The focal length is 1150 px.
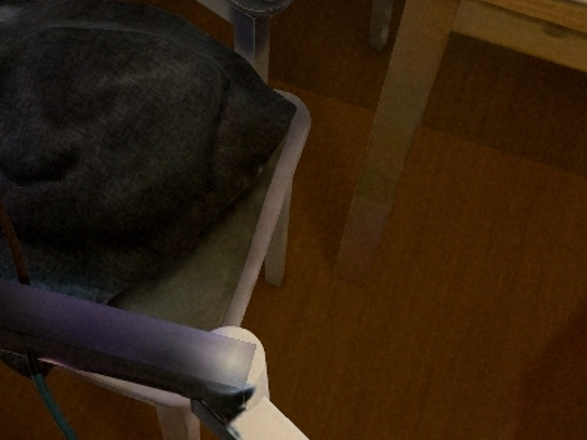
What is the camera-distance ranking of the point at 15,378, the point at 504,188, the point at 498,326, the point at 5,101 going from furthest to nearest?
the point at 504,188
the point at 498,326
the point at 15,378
the point at 5,101

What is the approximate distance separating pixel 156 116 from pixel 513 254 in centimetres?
85.7

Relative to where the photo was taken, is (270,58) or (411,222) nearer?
(411,222)

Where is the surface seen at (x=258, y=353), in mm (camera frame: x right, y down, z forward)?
(-13, 52, 446)

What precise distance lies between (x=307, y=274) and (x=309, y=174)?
187 millimetres

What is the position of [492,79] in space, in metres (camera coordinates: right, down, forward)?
(0.358, -0.253, 2.052)

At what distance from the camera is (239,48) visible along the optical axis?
5.179 feet

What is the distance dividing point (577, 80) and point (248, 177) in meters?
0.984

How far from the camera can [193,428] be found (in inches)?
52.34

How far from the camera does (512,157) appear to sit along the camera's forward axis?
77.73 inches

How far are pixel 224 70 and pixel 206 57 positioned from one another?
3.3 centimetres

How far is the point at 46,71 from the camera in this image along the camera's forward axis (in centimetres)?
117.4

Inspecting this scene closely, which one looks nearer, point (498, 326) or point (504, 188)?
point (498, 326)

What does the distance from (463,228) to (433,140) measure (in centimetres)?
17.7

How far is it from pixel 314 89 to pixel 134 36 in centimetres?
80.2

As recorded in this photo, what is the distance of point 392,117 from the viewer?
142.3cm

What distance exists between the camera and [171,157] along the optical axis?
4.017 feet

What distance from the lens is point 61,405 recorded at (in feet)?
5.536

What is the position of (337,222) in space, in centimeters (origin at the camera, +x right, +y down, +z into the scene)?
(7.2, 0.5, 187.8)

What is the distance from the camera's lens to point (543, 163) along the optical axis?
197.5 centimetres

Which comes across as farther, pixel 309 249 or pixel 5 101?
pixel 309 249

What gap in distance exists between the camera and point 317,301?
1807 mm

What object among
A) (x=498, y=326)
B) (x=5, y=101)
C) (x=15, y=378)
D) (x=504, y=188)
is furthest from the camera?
(x=504, y=188)
